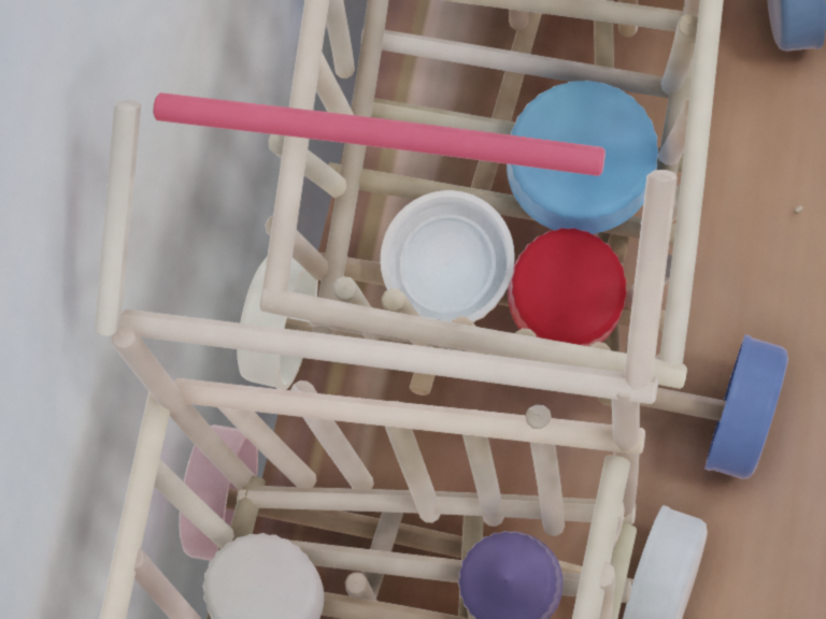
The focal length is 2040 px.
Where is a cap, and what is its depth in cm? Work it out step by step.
Pixel: (526, 588)
Endpoints: (459, 574), (562, 574)
Span in the image = 562 − 459 = 103 px
True span ≈ 2.1 cm
Depth = focal length × true span / span in the image = 2040 × 2.1 / 103 = 41.6 cm
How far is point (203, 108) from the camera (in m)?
0.341
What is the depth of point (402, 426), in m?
0.384
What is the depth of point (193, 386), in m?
0.390
